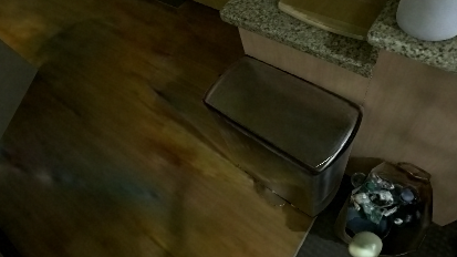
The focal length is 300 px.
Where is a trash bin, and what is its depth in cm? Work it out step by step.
Pixel: (256, 111)
Opposite edges: (203, 105), (346, 166)
Apparent size = √((346 - 203)² + (166 - 105)²) = 155 px
Real size ≈ 51.0 cm
Depth = focal length × real size / apparent size = 300 × 51.0 / 155 = 98.7 cm
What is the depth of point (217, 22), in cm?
216.3
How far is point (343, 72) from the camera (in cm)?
84.3
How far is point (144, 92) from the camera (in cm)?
190.5
